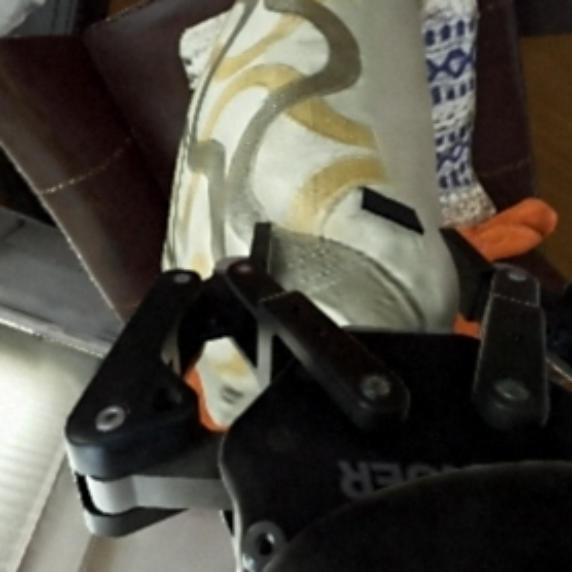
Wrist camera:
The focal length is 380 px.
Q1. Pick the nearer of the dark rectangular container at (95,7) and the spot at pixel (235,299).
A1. spot at pixel (235,299)

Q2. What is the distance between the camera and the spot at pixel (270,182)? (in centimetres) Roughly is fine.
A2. 16

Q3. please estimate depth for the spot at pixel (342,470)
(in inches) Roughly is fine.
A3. 3

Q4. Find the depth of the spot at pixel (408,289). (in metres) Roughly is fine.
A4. 0.12

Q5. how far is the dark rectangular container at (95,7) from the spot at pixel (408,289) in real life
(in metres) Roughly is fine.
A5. 1.19

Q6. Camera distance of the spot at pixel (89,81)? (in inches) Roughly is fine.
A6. 26

